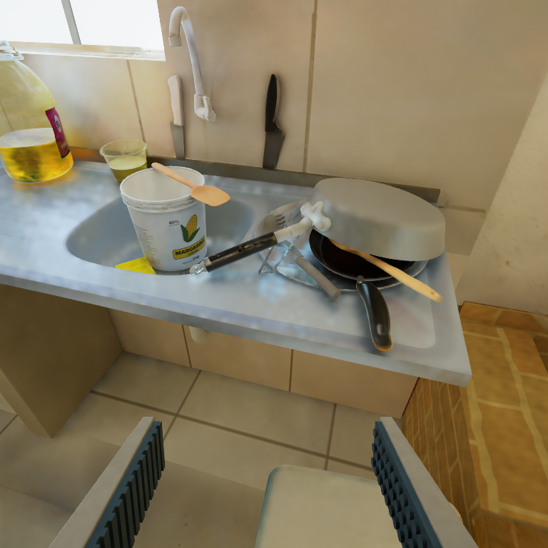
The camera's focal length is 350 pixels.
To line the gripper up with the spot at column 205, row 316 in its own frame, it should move 104 millimeters to the left and 93 millimeters down.
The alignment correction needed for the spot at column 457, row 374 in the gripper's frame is 249 millimeters to the right and 145 millimeters down.
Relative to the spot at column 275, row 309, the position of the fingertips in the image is lower.
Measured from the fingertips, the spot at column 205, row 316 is 418 millimeters away.
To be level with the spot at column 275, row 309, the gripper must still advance 422 millimeters.
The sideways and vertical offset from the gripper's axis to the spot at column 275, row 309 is 5 millimeters to the right and 90 millimeters down.
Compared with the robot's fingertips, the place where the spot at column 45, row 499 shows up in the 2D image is lower.
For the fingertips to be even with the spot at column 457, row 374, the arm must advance 307 millimeters.
